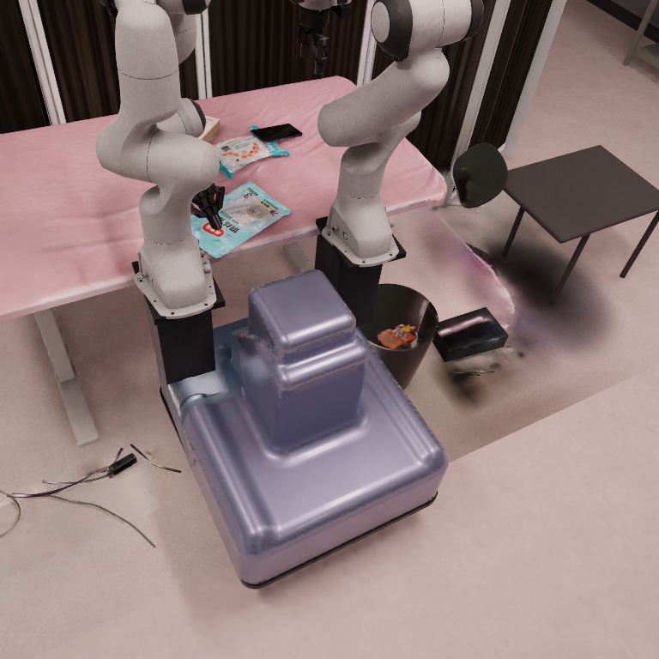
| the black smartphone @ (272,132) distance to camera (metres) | 2.01 |
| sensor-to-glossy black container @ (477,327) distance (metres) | 2.48 |
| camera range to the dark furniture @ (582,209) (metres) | 2.44 |
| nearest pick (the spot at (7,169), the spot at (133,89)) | spot at (133,89) |
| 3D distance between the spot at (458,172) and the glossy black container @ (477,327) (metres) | 0.60 |
